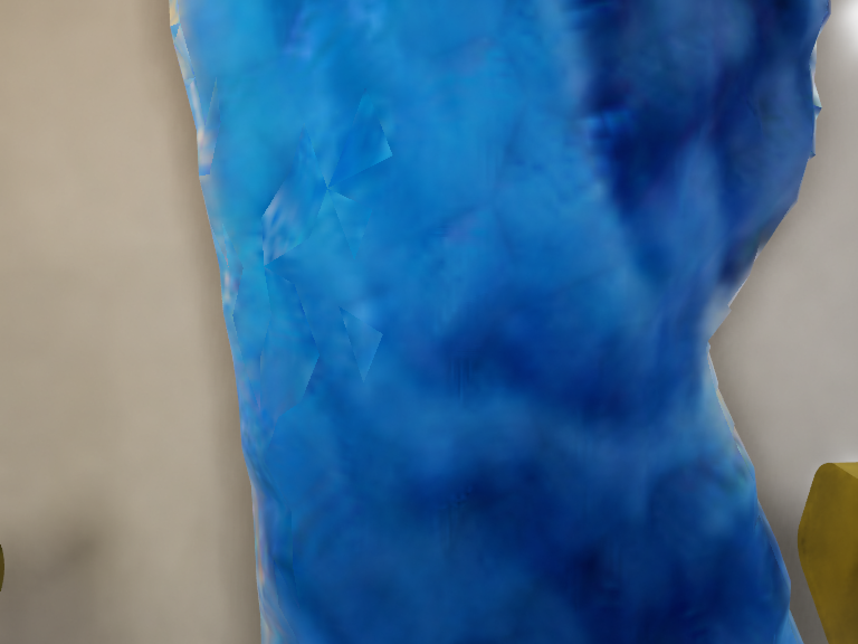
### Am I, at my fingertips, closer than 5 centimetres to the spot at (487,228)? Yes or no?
yes

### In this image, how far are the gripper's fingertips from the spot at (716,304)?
5.1 centimetres

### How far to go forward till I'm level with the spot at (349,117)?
2.3 centimetres

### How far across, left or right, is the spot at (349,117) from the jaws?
left 0.5 centimetres

